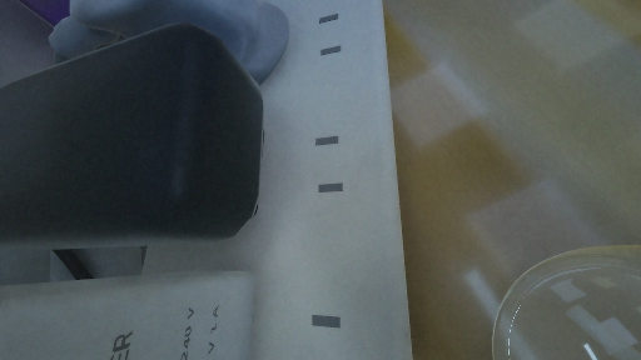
the black power adapter at <170, 168> camera depth (centimeters)	3.4
the point at <570, 0> depth value (centimeters)	8.5
viewer distance to the point at <76, 259> (centimeters)	8.4
far object the point at <398, 55> vs the point at <361, 81>	point at <398, 55>
